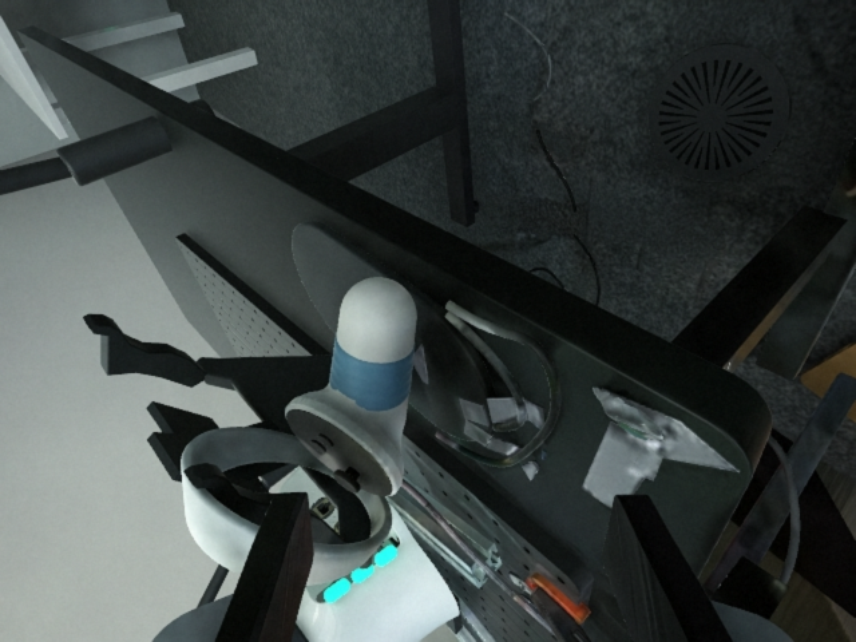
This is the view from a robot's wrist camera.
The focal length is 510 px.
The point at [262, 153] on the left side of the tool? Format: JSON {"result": true}
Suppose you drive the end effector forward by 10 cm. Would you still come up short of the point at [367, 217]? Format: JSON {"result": true}
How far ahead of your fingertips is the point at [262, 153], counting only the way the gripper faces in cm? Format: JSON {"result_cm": 27.9}
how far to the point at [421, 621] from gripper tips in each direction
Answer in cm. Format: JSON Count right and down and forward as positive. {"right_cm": -1.2, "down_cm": 31.0, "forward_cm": 18.7}
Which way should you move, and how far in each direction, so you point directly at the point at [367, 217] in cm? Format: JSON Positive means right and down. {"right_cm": -4.0, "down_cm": -2.5}
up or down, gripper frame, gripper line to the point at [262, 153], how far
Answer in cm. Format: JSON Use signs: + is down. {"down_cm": -4.9}
